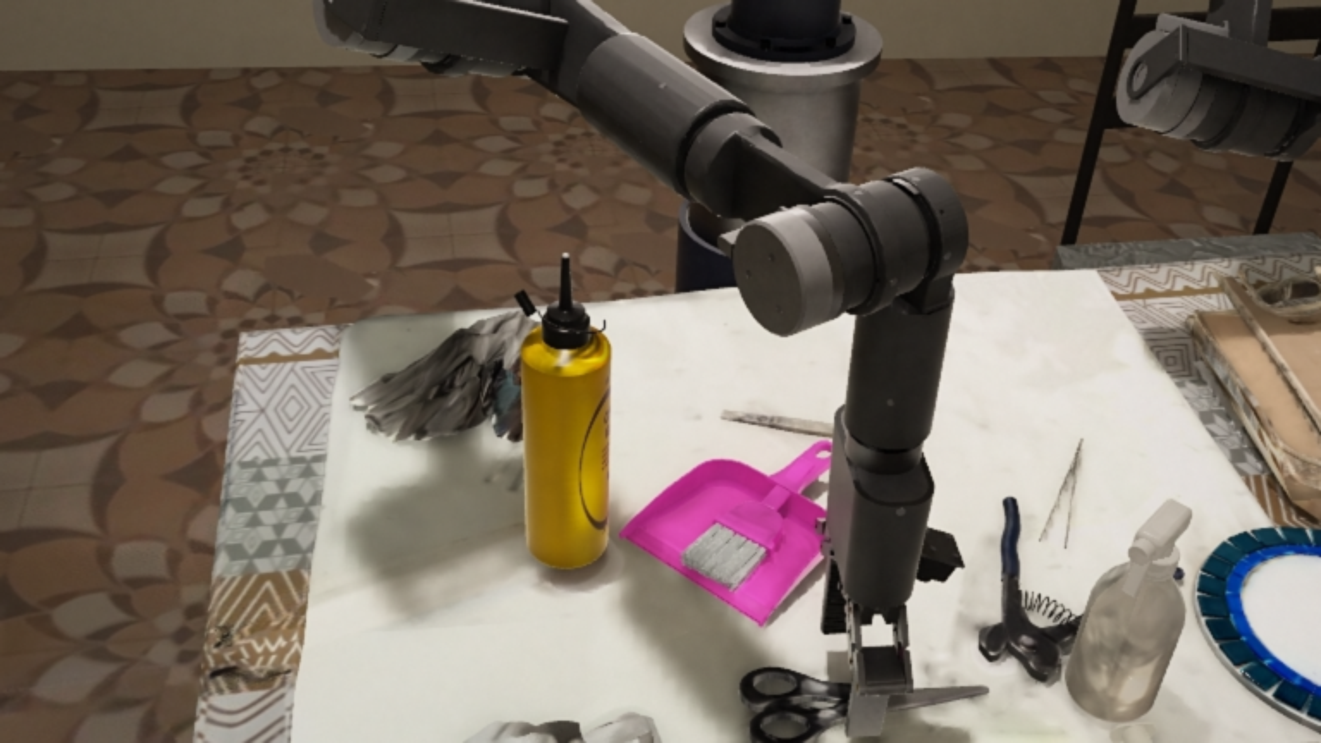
What width must the gripper clear to close on the yellow glue bottle near (x=556, y=504) (cm)? Roughly is fine.
6 centimetres
Which of the crumpled grey rag and the yellow glue bottle near (x=556, y=504) is the camera farther from?
the crumpled grey rag
Would you say the translucent spray bottle near (x=1124, y=647) or the pink dustpan is farther from the camera?
the pink dustpan
